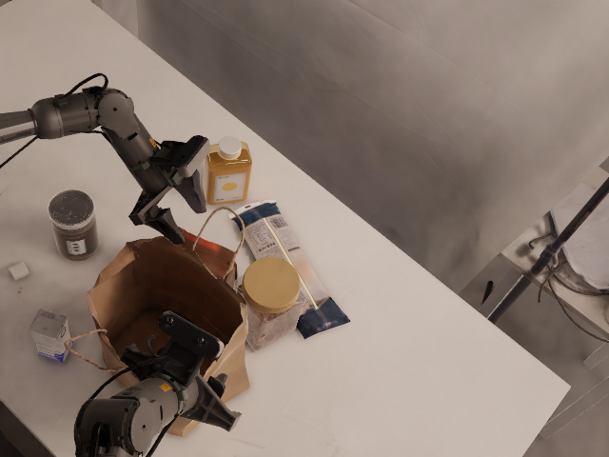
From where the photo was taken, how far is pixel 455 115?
5.371 ft

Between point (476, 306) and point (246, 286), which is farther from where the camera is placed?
point (476, 306)

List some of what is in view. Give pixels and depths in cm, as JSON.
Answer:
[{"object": "dark can", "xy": [75, 214], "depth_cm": 128.3}, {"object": "small white box", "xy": [48, 333], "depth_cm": 118.9}, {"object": "clear jar", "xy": [264, 292], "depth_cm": 122.0}, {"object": "yellow bottle", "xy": [221, 172], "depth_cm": 138.7}, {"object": "bottle cap", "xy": [231, 143], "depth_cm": 136.8}]

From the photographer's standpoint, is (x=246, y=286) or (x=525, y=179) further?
(x=525, y=179)

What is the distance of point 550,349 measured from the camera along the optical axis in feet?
7.476

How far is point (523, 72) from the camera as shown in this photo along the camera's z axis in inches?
56.65

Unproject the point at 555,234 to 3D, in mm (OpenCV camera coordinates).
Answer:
(561, 14, 1713)

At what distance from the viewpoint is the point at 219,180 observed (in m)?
1.405

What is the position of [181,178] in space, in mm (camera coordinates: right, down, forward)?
(-190, -77, 1178)

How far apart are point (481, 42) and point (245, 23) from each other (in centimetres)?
67.6

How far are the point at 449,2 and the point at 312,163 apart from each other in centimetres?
74.3

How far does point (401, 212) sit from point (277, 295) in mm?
849

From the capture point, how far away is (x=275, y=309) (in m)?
1.217

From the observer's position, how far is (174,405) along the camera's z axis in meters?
0.858

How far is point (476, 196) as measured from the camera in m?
1.702

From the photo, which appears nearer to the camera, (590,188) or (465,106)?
(465,106)

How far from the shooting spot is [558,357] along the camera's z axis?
226.9 cm

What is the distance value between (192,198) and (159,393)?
474 mm
